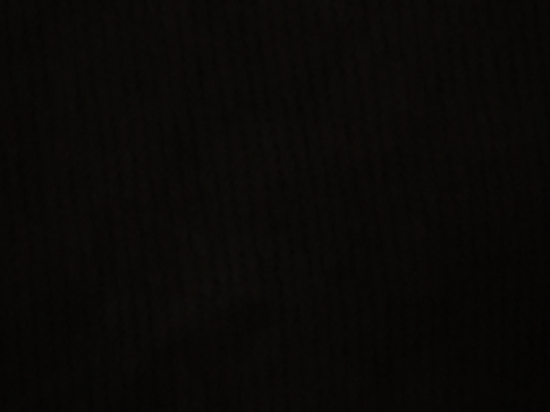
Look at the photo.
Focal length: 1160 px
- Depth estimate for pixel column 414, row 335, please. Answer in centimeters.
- 6.7 cm.
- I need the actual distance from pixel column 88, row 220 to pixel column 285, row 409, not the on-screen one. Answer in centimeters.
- 1.6 cm.
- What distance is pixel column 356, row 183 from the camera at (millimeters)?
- 63 mm.
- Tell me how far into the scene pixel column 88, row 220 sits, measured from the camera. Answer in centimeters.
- 6.1 cm.
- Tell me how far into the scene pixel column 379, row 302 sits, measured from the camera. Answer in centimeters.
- 6.5 cm.
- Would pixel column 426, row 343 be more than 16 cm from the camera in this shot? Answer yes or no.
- No.
